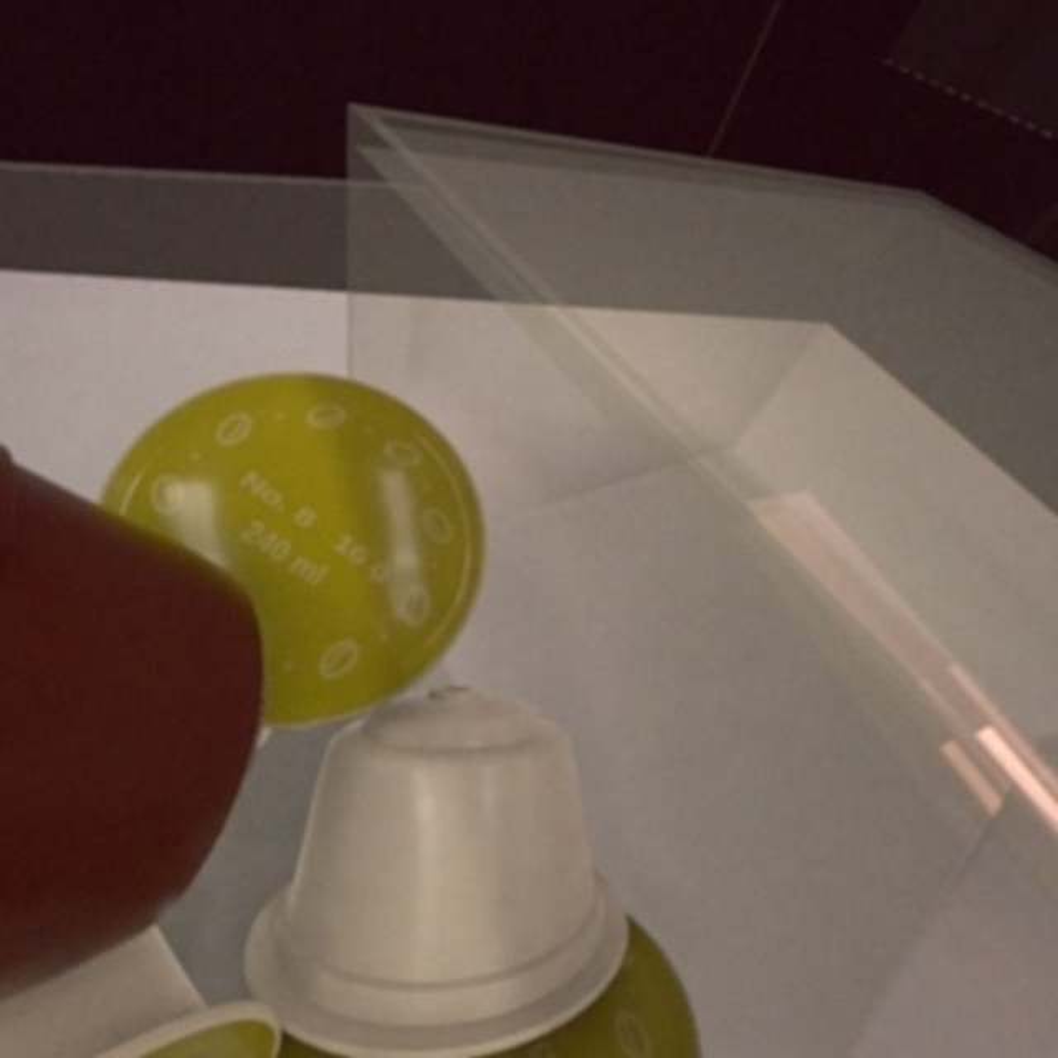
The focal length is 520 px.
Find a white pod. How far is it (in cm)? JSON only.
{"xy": [452, 872], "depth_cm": 6.4}
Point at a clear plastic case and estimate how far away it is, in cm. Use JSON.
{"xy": [812, 313], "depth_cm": 7.0}
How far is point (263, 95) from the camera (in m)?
0.863
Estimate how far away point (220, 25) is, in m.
0.790
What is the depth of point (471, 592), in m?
0.085
